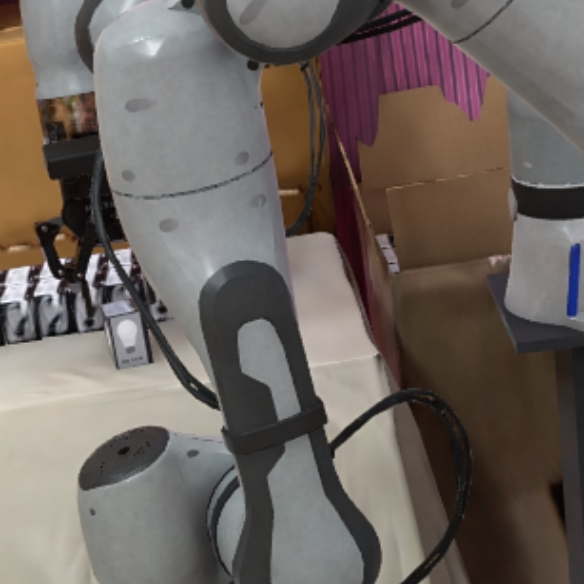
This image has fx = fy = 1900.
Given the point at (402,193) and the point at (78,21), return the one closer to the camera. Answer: point at (78,21)
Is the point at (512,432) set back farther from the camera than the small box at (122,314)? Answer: yes
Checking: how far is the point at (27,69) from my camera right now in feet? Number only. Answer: 7.0
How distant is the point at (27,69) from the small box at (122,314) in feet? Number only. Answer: 1.2
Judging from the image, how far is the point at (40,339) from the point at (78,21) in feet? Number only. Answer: 1.3
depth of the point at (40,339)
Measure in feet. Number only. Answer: 6.6
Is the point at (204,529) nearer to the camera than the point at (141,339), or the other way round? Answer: point at (204,529)
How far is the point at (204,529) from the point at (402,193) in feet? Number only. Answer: 2.7
